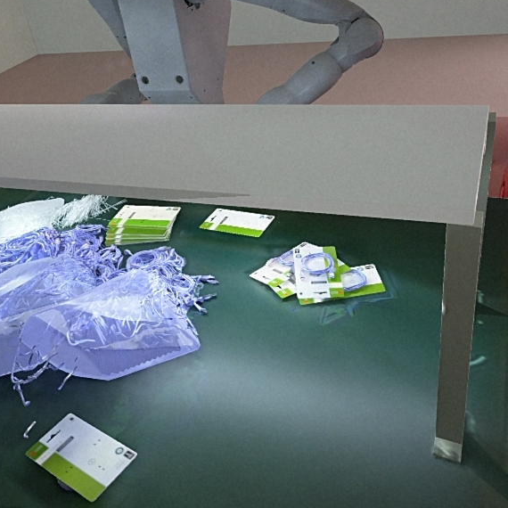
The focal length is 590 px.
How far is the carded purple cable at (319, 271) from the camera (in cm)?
134.1
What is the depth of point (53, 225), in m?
1.748
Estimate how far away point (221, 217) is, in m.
1.626
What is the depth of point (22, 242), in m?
1.446
